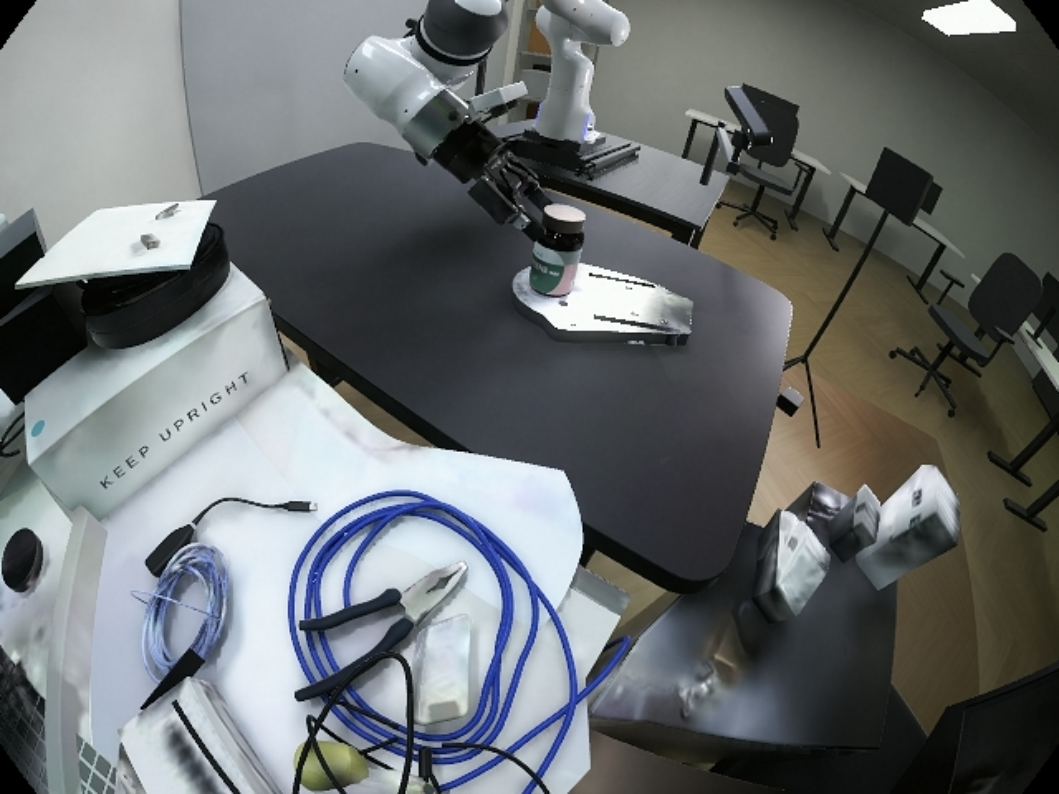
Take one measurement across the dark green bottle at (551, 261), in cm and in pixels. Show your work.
Physical span ~ 6.1 cm
Edges: (532, 258), (577, 267)
Span in pixels = sqrt((577 - 532)**2 + (267 - 258)**2) = 46 px
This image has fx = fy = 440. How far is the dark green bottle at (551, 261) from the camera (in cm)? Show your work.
Depth = focal length * physical span / span in pixels = 440 * 6.1 / 46 = 58.3 cm
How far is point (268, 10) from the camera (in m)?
1.079
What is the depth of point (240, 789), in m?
0.163
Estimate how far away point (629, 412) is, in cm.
48.8
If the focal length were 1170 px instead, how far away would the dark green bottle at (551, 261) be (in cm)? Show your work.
Depth = focal length * physical span / span in pixels = 1170 * 6.1 / 46 = 155.2 cm
